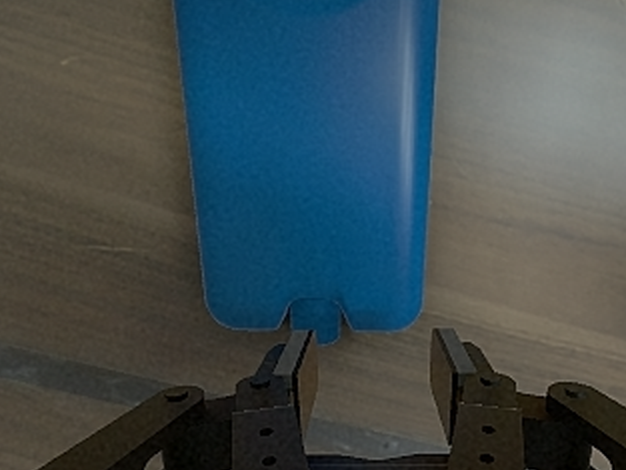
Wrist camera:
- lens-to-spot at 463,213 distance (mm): 198
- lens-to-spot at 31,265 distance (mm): 225
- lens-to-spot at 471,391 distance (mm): 101
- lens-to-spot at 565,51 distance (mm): 186
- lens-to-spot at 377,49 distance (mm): 170
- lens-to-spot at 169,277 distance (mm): 218
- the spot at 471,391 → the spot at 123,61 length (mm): 180
